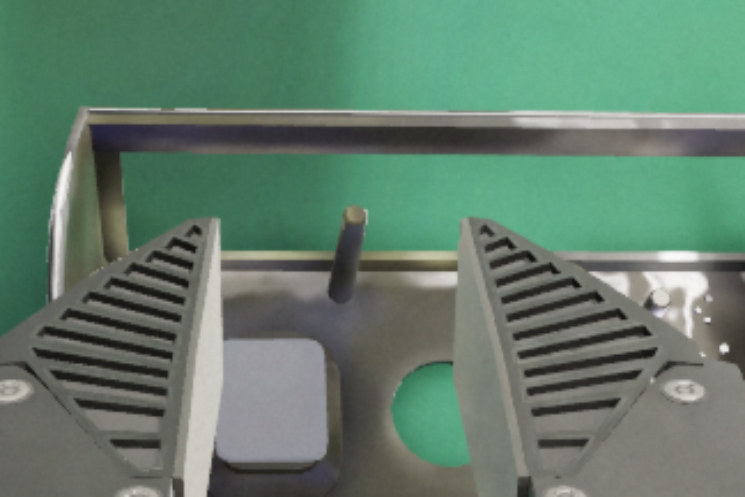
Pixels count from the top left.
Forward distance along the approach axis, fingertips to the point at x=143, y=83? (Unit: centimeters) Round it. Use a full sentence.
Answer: Counting only the direction the gripper points, the point at x=143, y=83 is ahead of the jaw tips by 22 centimetres.
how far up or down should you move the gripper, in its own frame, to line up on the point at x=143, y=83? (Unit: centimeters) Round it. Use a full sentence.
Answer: The TCP, moving up or down in the gripper's own frame to center on the point at x=143, y=83, needs to go 4 centimetres down.
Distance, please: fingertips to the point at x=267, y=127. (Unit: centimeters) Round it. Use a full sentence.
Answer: Right now, the point at x=267, y=127 is 14 centimetres from the gripper tips.
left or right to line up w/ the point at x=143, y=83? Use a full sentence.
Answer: Horizontally, the point at x=143, y=83 is offset from the gripper to the left.
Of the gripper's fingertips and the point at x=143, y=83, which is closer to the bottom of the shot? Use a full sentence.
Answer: The gripper's fingertips are closer to the bottom edge than the point at x=143, y=83.
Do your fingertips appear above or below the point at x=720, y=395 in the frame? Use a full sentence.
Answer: The fingertips appear above the point at x=720, y=395 in the frame.
